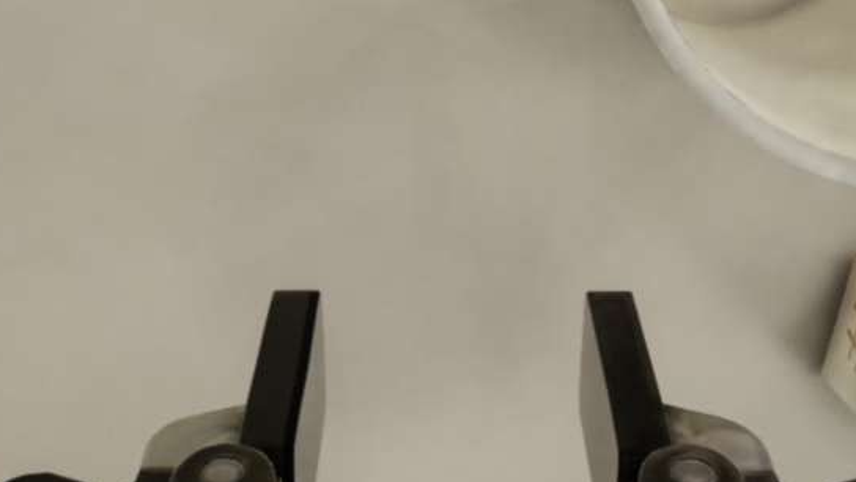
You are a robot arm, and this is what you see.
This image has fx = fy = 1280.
Tell me which way, left or right, the TCP should go for the spot at pixel <708, 293>.
1) left
2) right
-> 2
How far does the arm still need to advance before the fingertips are even with the spot at pixel <708, 293>?
1) 0.087 metres
2) 0.163 metres
3) 0.306 metres
-> 1
How far left or right, up or down, and forward or back must the fingertips move to reach the spot at pixel <21, 394>?
1) right 0.096 metres, then up 0.066 metres, then forward 0.077 metres
2) right 0.096 metres, then down 0.066 metres, then forward 0.077 metres
3) left 0.096 metres, then up 0.066 metres, then forward 0.077 metres
4) left 0.096 metres, then down 0.066 metres, then forward 0.077 metres
-> 4
